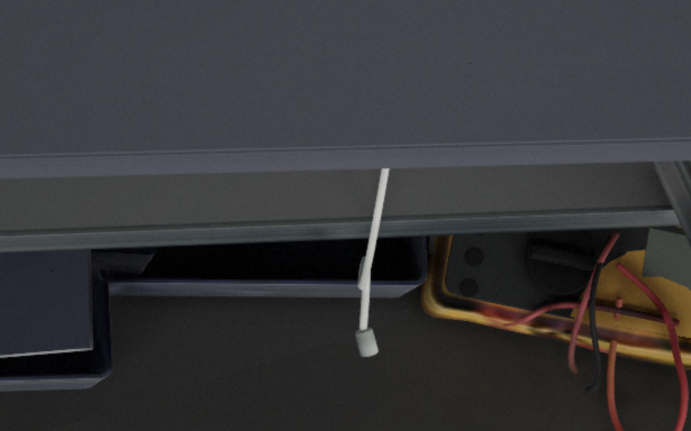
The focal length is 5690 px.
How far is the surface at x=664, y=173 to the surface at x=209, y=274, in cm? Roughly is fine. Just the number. 33
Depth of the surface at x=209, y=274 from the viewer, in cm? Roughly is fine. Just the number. 339
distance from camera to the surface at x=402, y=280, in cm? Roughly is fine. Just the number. 335
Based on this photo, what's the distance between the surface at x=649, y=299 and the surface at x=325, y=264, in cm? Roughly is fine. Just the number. 20
